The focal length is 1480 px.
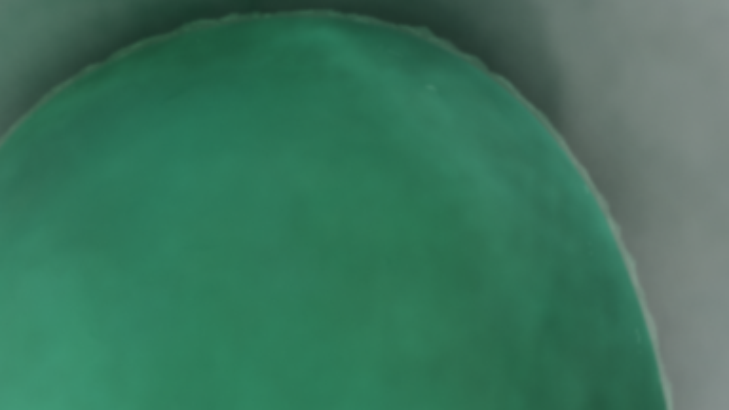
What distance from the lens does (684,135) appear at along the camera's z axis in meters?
0.14

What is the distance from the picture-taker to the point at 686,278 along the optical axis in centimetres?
14.8

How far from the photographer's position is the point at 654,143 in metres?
0.14

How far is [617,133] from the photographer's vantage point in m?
0.14

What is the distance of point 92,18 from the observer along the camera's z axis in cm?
12.6

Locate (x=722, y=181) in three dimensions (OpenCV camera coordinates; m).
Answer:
(0.033, -0.002, 0.139)

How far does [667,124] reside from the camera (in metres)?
0.14

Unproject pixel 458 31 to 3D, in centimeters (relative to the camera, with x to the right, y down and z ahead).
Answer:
(0.8, -1.6, 13.3)

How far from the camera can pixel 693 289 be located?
0.15m

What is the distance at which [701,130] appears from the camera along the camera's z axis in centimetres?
13.5

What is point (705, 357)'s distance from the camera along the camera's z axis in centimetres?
15.2

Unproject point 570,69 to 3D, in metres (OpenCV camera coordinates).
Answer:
(0.019, -0.012, 0.135)
